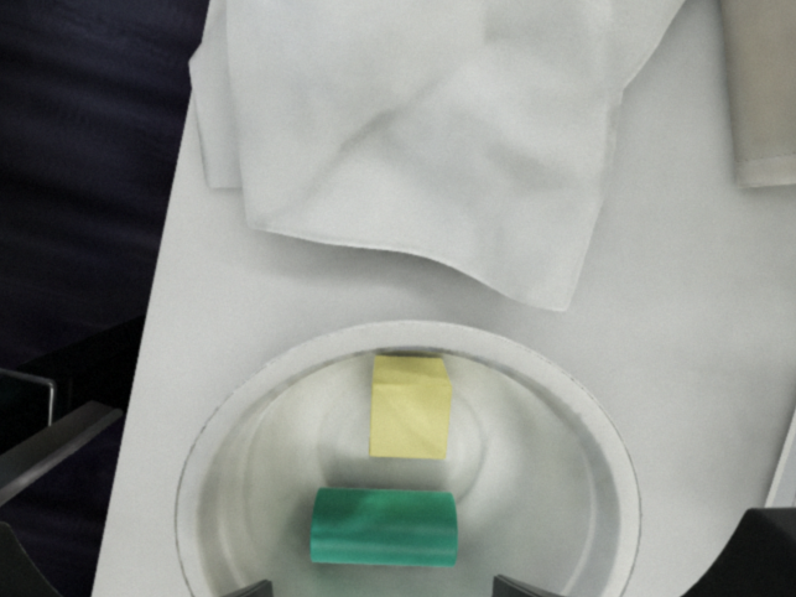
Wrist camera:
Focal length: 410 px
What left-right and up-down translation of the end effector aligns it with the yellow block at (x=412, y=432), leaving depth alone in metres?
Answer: Move the gripper 0.011 metres to the right and 0.043 metres up.
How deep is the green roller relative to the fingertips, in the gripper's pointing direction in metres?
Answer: 0.030 metres in the pointing direction.
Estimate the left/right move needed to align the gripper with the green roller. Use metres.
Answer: It comes to 0.014 metres to the left.
